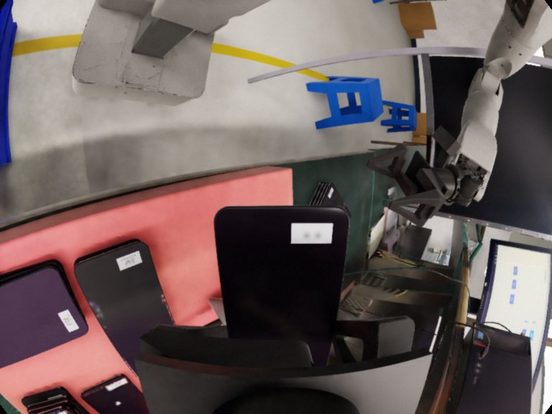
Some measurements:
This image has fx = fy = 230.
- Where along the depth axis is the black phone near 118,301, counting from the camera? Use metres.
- It's about 0.171 metres away.
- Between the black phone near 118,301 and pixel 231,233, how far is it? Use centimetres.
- Close to 14.8 centimetres.
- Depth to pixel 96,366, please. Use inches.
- About 6.6 inches.
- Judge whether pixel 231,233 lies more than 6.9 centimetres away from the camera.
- Yes.
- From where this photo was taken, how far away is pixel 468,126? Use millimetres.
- The camera is 361 millimetres from pixel 468,126.
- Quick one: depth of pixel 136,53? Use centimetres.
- It's roughly 55.8 centimetres from the lens.
